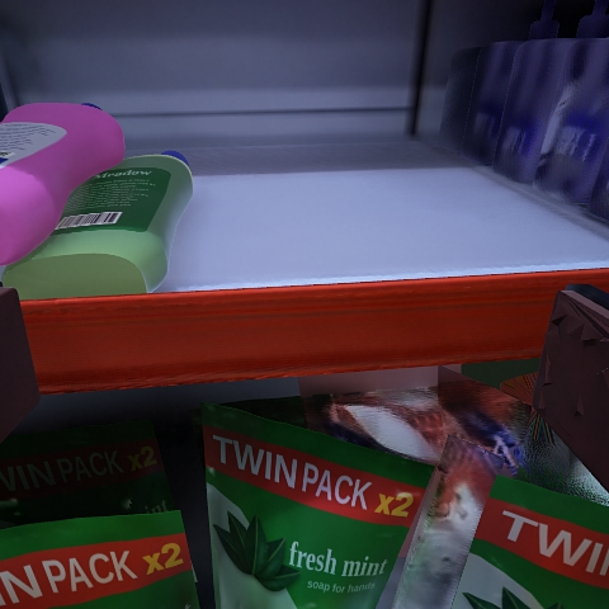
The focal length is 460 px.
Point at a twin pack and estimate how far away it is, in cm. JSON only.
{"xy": [282, 525], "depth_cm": 33.2}
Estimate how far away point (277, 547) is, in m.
0.335
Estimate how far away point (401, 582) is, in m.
0.399
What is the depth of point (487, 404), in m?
0.369
